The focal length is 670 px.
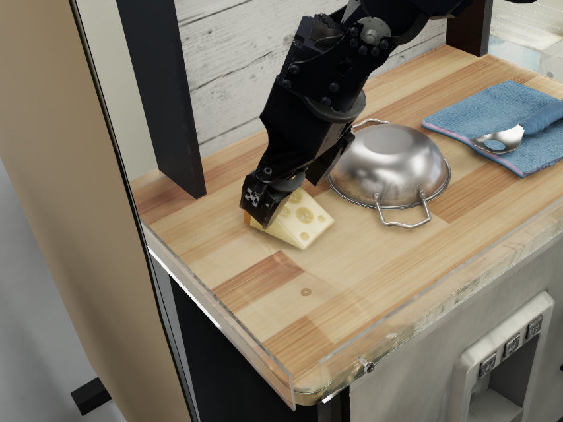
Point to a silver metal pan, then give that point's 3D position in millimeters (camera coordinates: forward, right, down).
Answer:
(395,153), at (494, 84, -42)

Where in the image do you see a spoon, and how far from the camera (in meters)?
[544,115], 0.534 meters

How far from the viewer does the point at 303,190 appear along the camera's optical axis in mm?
486

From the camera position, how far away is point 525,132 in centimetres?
52.9

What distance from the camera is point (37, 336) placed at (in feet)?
3.669

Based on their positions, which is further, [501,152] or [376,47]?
[501,152]

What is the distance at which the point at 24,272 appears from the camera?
1245 millimetres

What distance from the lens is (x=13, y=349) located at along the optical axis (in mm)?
1102

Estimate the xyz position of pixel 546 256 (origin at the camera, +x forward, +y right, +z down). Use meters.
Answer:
(0.536, 0.212, 0.037)

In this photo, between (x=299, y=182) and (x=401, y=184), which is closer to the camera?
(x=299, y=182)

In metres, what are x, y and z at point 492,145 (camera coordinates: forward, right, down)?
(0.528, 0.166, -0.052)

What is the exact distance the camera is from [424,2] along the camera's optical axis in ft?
0.954

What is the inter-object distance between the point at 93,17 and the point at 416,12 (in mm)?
811

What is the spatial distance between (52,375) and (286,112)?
80.5 cm

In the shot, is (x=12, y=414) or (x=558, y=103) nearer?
(x=558, y=103)

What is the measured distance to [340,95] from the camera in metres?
0.364

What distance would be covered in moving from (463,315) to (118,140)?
2.620 ft

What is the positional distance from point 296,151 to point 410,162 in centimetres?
11.2

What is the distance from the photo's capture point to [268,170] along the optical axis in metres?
0.400
